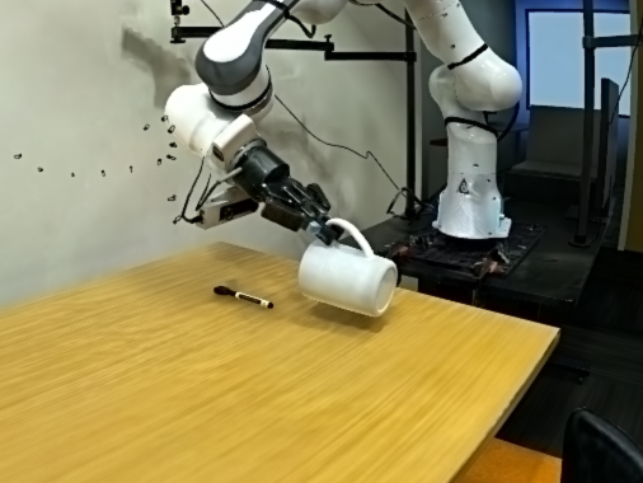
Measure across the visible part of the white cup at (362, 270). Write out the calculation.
Actual size ≈ 13.8 cm
Edges: (305, 251), (396, 282)
Apparent size = √((396 − 305)² + (282 − 251)²) = 96 px
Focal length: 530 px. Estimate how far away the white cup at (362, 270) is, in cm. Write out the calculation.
Distance = focal length × actual size ÷ apparent size = 530 × 13.8 ÷ 96 = 76.2 cm
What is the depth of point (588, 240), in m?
1.198
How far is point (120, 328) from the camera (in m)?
0.770
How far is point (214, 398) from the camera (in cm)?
58.9
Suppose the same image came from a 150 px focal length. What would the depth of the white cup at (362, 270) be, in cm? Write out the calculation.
Distance = focal length × actual size ÷ apparent size = 150 × 13.8 ÷ 96 = 21.6 cm
